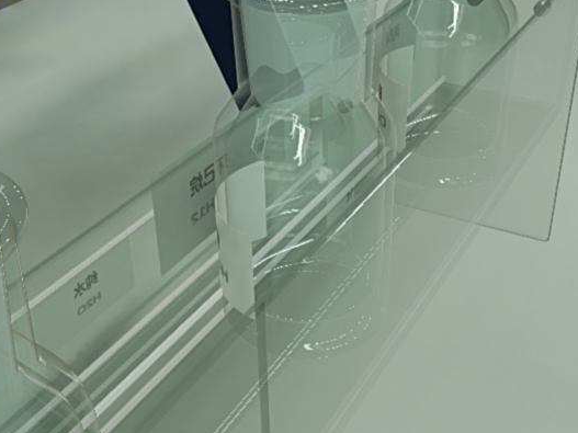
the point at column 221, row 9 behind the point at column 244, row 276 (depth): 8 cm
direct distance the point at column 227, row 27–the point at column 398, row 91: 6 cm
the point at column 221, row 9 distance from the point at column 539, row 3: 13 cm
